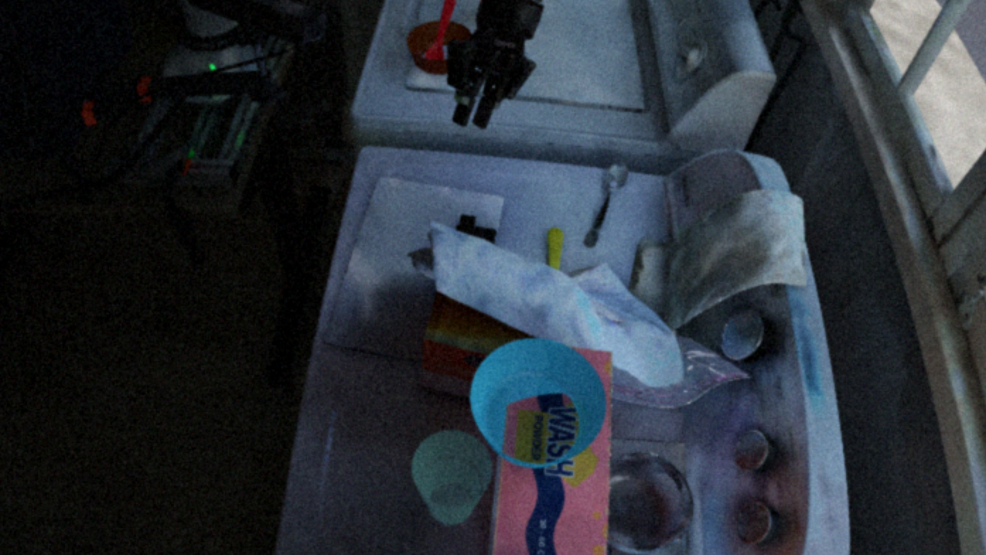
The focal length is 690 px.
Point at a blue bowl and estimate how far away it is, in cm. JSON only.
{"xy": [529, 365], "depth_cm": 64.8}
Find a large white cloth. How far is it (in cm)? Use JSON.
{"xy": [560, 299], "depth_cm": 78.9}
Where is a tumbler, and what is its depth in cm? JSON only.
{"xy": [459, 455], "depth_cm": 74.8}
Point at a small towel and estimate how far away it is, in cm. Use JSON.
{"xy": [700, 275], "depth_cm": 90.8}
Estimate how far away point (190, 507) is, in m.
1.606
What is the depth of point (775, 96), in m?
1.336
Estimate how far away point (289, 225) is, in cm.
162.7
